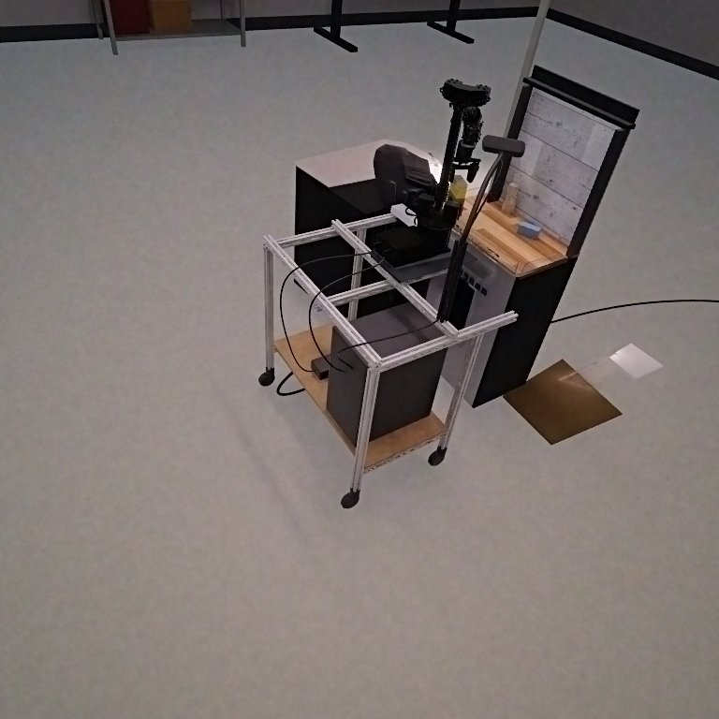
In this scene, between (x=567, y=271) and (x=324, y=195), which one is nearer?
(x=567, y=271)

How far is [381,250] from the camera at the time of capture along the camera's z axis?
144.2cm

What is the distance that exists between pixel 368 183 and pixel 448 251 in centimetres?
57.1

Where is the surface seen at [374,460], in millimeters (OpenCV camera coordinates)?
(40, 260, 1466)

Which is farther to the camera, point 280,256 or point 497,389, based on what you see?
point 497,389

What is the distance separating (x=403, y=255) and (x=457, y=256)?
249mm

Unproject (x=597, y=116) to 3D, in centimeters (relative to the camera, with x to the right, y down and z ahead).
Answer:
(59.3, -60.4, 141.0)

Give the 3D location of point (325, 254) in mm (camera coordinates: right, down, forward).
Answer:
(-122, -377, 2031)

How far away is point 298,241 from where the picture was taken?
155.1 cm

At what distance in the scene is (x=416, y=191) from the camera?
1.830m

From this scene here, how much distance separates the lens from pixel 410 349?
1.249 meters

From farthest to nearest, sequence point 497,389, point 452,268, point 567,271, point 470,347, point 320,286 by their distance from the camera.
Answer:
point 320,286
point 497,389
point 567,271
point 470,347
point 452,268

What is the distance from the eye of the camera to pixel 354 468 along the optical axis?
1450 millimetres

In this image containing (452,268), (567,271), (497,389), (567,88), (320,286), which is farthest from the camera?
(320,286)

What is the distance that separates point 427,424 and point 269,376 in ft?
1.826

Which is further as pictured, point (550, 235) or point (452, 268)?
point (550, 235)

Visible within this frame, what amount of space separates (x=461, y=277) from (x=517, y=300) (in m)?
0.196

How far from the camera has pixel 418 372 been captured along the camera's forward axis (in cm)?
141.5

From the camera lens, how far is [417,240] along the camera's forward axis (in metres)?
1.422

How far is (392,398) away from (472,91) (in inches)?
28.64

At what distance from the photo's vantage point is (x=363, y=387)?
132.9cm

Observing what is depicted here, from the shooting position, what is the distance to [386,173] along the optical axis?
1925mm

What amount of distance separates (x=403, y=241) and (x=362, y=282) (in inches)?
21.63
